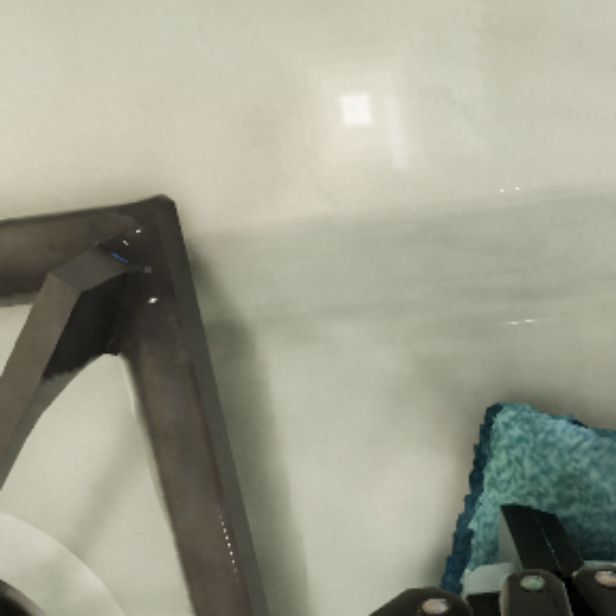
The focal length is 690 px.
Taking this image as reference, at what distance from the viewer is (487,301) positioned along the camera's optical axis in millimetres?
174

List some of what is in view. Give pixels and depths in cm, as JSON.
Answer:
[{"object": "grate", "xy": [94, 297], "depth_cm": 14.5}]

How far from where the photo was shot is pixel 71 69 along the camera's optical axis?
0.543 ft

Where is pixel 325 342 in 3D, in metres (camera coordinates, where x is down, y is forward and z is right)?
(0.010, 0.188, 0.006)

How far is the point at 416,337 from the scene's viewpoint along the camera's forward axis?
182 millimetres

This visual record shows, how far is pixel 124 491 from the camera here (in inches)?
8.19

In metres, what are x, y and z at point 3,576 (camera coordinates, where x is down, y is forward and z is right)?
(0.082, 0.215, -0.088)

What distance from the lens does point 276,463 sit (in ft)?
0.644

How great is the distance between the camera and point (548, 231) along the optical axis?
154mm

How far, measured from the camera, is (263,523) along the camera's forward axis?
0.200 metres

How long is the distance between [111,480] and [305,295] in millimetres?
83

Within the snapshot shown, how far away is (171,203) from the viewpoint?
0.529 ft
